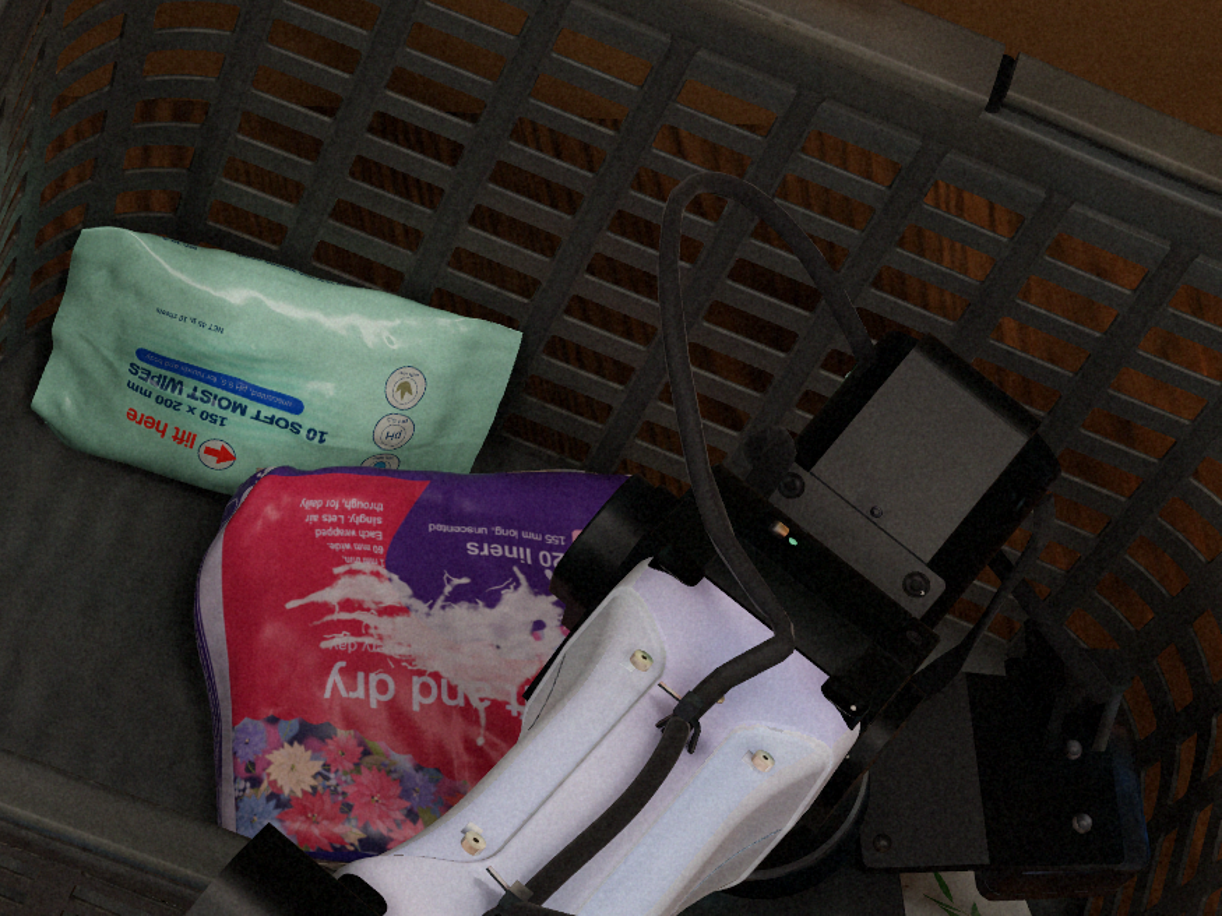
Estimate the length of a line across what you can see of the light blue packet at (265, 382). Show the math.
Real span ~ 13.0 cm
Edge pixels: (53, 327), (484, 439)
Apparent span = sqrt((484 - 53)**2 + (439 - 327)**2) = 445 px
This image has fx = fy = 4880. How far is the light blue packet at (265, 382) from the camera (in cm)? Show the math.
Depth = focal length * real span / apparent span = 4880 * 13.0 / 445 = 142.6 cm
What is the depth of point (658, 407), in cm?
141.9
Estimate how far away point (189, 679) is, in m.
1.416
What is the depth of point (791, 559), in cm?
112.2
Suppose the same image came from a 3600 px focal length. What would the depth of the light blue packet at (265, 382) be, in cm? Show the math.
Depth = focal length * real span / apparent span = 3600 * 13.0 / 445 = 105.2 cm
